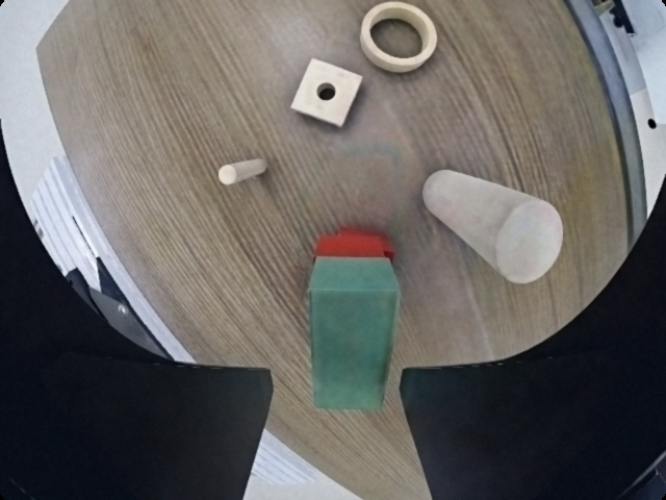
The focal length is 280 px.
What distance separates the tall cylinder at pixel (513, 245) from the camera in centimeters? Leave out the unit.
Answer:
8
Camera distance of the thin wooden peg at pixel (225, 176) in centimeters? Leave out the unit.
Answer:
11
Which is more close to camera, the green arch at pixel (353, 347) or the small square block at pixel (312, 81)?
Answer:
green arch
